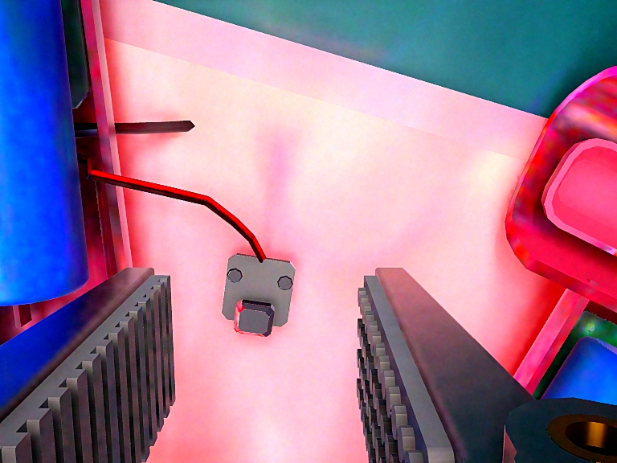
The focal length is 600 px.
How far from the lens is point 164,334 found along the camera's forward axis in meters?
0.093

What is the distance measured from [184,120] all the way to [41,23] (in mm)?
39

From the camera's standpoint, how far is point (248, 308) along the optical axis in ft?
0.478

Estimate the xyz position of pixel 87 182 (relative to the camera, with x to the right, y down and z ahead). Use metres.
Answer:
(-0.053, -0.012, 0.142)

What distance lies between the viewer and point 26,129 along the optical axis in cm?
11.1

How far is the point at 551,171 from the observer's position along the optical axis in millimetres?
142

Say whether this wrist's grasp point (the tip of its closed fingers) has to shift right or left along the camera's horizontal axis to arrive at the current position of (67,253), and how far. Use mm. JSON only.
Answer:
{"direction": "left", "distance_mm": 41}

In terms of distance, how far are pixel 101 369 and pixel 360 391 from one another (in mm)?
42

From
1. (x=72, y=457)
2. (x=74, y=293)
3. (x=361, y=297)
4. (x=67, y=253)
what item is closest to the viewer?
(x=72, y=457)

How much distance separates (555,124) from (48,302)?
12.9cm

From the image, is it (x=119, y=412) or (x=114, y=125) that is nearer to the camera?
(x=119, y=412)

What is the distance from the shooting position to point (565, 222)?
13.4cm

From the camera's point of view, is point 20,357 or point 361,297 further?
point 361,297

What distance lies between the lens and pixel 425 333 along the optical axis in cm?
6.7

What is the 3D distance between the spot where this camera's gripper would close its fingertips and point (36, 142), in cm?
5.8

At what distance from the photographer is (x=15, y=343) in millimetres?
64

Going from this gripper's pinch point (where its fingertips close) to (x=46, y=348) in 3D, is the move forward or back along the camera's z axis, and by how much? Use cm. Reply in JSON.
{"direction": "back", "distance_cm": 3.4}

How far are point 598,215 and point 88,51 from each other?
118mm

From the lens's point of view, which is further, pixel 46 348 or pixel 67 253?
pixel 67 253

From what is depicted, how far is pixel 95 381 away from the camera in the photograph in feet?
0.206

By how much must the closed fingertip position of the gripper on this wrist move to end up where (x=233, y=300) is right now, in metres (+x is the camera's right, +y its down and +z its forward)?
(-0.011, -0.001, 0.051)

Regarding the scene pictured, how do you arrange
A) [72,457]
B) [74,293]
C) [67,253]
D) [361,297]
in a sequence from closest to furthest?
[72,457] → [361,297] → [67,253] → [74,293]

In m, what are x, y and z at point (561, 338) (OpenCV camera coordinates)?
(0.056, 0.023, 0.132)

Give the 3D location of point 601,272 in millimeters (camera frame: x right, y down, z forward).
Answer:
(68, 9, 138)

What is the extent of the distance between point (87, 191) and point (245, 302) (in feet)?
0.152

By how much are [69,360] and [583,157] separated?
118mm

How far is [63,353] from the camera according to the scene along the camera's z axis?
62 millimetres
